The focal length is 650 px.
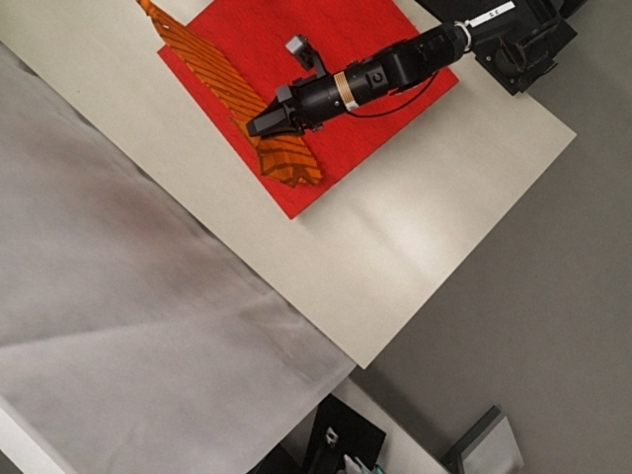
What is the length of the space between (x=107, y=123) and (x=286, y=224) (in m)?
0.505

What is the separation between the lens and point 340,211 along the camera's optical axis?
148.3 cm

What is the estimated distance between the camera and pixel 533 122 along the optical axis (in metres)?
1.414

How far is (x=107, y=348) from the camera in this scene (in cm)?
74.5

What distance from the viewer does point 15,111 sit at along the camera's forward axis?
1223 millimetres

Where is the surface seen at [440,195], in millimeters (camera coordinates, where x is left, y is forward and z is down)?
(-280, 1448, -94)

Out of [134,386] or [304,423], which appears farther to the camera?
[304,423]

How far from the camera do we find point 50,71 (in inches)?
62.30

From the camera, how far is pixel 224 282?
1285mm

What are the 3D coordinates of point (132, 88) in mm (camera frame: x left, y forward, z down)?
(440, 1551, -357)

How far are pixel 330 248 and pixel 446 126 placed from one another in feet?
1.242

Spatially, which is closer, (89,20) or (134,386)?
(134,386)

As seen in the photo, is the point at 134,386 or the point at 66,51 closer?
the point at 134,386

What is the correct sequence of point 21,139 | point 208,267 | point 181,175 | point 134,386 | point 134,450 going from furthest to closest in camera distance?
point 181,175 > point 208,267 > point 21,139 > point 134,386 > point 134,450

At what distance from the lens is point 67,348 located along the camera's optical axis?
27.02 inches

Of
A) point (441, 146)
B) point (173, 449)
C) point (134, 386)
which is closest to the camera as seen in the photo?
point (173, 449)

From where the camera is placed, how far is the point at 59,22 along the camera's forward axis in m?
1.576

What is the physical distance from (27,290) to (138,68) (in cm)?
95.3

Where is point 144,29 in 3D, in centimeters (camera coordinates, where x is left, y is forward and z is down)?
(40.9, 154.3, -49.6)

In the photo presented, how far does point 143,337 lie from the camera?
83.4cm

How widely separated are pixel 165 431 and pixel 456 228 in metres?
0.918

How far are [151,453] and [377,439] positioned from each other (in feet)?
3.009

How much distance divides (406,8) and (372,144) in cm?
33.7
